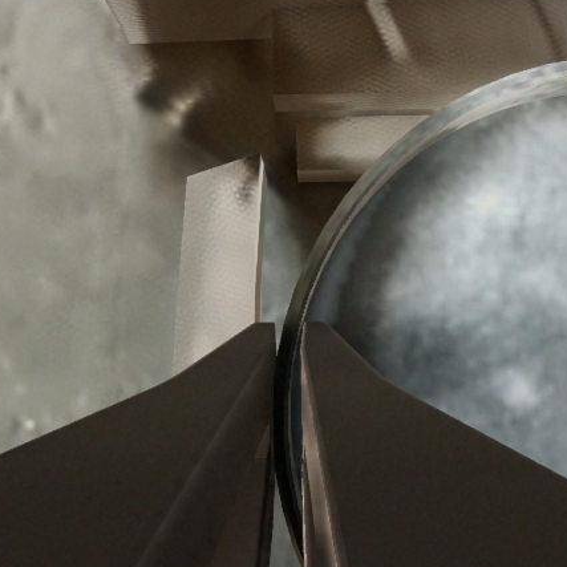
What distance separates the point at (235, 420) from the camera, in millimeters? Don't use digits.
seventy millimetres
At what distance from the camera does the point at (259, 510) appear, in millimeters? Don't use digits.
ninety-four millimetres
Kindly provide the distance between the point at (333, 75) and the point at (401, 7). (Unit: millimeters) Don't use digits.
sixty-eight millimetres
What depth would a depth sensor at the camera report for the point at (333, 75), in millimeters? Don't use digits.
five hundred seventy millimetres
Of the point at (405, 92) and the point at (336, 279), which one is farther from the camera?
the point at (405, 92)
Estimate how far from the lens the point at (299, 396) is. (Unit: millimeters) Don't use digits.
one hundred fourteen millimetres
